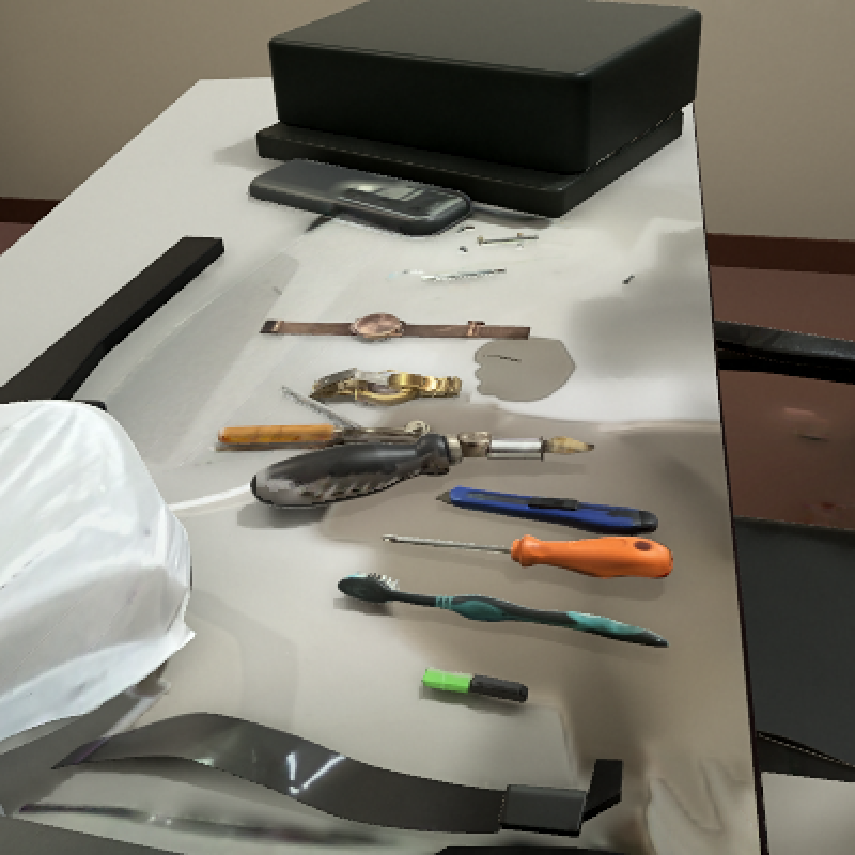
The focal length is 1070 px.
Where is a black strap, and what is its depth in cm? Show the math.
Position in the image: (372, 791)
Edges: (81, 745), (613, 805)
Apparent span = sqrt((613 - 81)^2 + (805 - 745)^2) = 535 px
True span: about 26.5 cm
Distance from the camera = focal length * true span / apparent span = 1070 * 26.5 / 535 = 53.0 cm
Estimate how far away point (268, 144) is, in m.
1.26
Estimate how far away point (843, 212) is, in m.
2.42
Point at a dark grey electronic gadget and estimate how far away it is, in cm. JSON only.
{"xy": [385, 193], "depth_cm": 110.4}
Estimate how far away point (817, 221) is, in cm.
245.6
